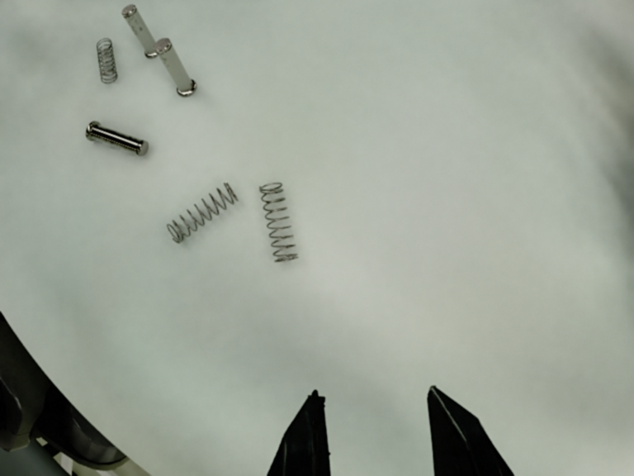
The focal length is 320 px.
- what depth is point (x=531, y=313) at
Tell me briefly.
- 212 mm, roughly.
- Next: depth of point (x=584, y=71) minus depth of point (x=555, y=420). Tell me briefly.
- Roughly 48 mm farther from the camera.
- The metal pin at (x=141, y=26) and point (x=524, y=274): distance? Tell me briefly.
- Roughly 361 mm.
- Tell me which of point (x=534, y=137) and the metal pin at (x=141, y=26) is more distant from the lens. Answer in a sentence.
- It's point (x=534, y=137).
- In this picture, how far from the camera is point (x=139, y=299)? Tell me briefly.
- 199 mm.
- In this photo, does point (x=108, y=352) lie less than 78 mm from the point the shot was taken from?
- no
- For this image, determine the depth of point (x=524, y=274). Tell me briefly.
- Roughly 215 mm from the viewpoint.
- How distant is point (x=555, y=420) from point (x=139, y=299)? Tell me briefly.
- Around 368 mm.
